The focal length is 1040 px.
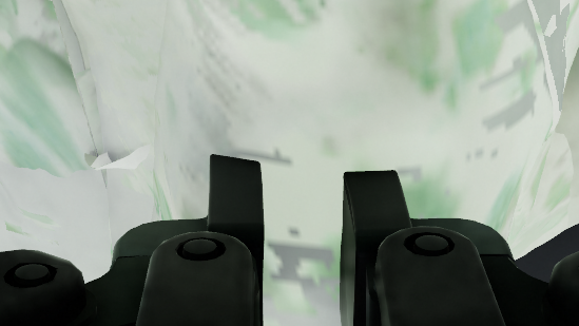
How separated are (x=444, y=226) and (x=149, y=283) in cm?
4.1

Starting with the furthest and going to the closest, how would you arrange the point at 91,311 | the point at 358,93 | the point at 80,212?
the point at 80,212 → the point at 358,93 → the point at 91,311

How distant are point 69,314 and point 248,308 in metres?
0.02

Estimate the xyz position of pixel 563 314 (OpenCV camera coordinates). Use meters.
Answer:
(0.029, 0.016, 0.110)

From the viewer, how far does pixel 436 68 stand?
0.14 m

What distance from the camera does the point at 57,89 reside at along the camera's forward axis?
0.19 meters

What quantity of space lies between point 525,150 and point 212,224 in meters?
0.06

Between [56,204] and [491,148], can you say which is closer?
[491,148]

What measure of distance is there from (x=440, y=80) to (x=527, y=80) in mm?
21

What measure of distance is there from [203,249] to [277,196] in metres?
0.03

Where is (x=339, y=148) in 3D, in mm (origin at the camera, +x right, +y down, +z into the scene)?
(7, -2, 143)

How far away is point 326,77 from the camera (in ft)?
0.46

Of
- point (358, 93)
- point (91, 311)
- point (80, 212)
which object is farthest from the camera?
point (80, 212)

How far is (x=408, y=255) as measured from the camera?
0.12m

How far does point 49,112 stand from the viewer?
0.626 feet

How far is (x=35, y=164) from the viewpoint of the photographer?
0.20 metres

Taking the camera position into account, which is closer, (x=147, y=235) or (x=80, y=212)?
(x=147, y=235)

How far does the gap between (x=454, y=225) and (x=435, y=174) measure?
0.01 metres

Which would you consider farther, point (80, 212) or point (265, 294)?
point (80, 212)

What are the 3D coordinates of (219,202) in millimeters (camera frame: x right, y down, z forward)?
(-9, 5, 133)

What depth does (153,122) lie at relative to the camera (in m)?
0.17

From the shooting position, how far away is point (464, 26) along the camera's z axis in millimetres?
140

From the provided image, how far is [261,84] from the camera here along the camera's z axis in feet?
0.46
